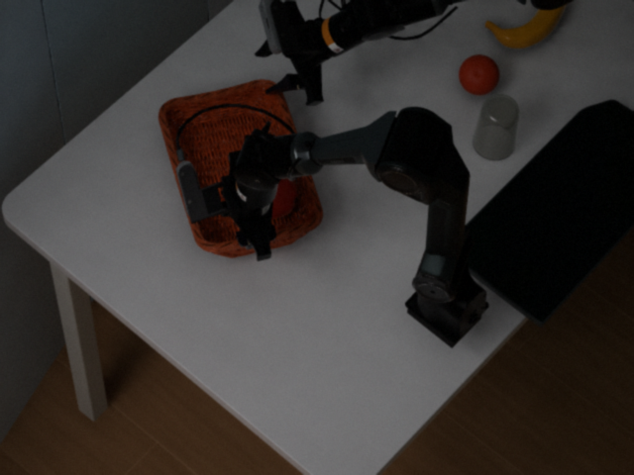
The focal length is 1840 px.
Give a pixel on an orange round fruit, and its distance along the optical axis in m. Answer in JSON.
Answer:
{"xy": [480, 69], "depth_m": 2.890}

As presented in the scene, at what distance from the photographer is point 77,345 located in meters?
3.176

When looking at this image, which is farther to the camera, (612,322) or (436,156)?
(612,322)

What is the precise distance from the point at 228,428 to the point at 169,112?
32.33 inches

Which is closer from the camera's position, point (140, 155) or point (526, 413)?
point (140, 155)

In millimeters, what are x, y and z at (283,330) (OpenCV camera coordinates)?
(-49, 136, 2707)

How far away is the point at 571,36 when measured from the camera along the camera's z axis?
299.4 cm

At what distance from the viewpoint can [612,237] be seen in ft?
9.150

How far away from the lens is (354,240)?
9.145ft

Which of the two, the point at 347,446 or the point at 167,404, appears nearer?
the point at 347,446

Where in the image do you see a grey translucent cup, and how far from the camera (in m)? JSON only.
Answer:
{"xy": [501, 128], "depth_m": 2.794}

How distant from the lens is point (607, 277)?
363.0cm

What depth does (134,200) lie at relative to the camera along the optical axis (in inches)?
110.75

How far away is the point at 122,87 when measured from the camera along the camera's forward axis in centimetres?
316.2

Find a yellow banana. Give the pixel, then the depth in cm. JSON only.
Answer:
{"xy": [543, 22], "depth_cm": 296.2}

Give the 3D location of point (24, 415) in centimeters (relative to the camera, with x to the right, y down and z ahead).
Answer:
(-54.8, 33.3, 344.6)

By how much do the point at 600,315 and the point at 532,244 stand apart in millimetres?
851

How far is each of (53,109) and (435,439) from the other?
99.2 centimetres

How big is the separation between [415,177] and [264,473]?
1272mm

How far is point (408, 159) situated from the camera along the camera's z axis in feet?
7.399
